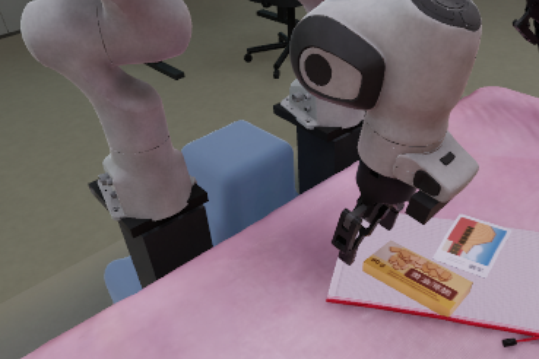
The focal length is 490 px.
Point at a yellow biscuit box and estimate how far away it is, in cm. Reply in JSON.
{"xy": [428, 283], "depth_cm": 76.3}
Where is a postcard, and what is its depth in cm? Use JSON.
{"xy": [472, 238], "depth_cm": 86.3}
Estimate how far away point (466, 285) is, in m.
0.756
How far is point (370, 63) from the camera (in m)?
0.454
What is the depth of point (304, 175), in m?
1.319
